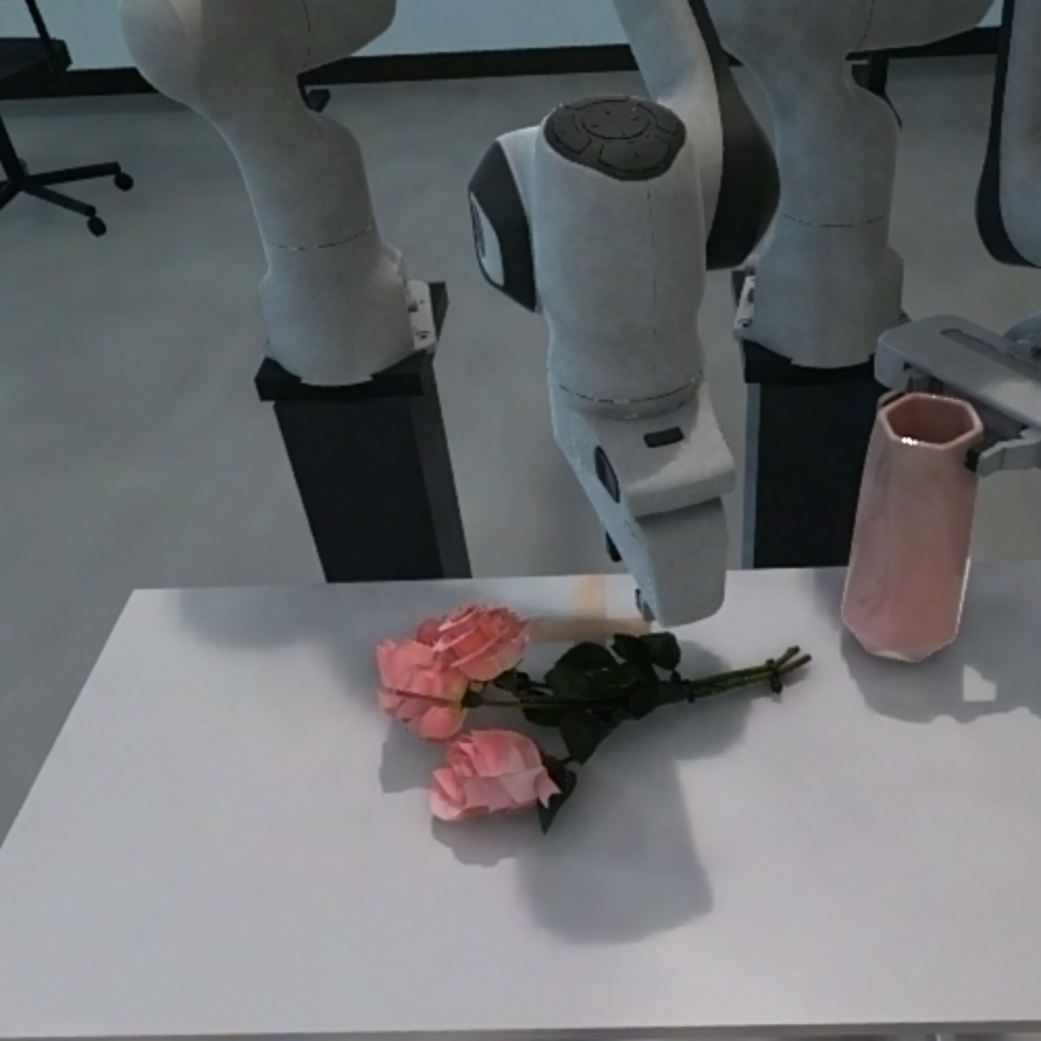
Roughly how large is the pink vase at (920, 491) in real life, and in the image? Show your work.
Actual span ≈ 19.4 cm
Endpoints: (894, 657), (935, 396)
Span in the image = √((935 - 894)² + (657 - 396)²) = 264 px
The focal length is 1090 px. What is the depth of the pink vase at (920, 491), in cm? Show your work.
Distance from the camera = focal length × actual span / span in the image = 1090 × 19.4 / 264 = 80.1 cm
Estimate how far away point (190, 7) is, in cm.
84.3
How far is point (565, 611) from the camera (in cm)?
88.7
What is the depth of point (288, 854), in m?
0.721
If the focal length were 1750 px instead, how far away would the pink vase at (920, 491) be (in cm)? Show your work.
Distance from the camera = focal length × actual span / span in the image = 1750 × 19.4 / 264 = 128.6 cm
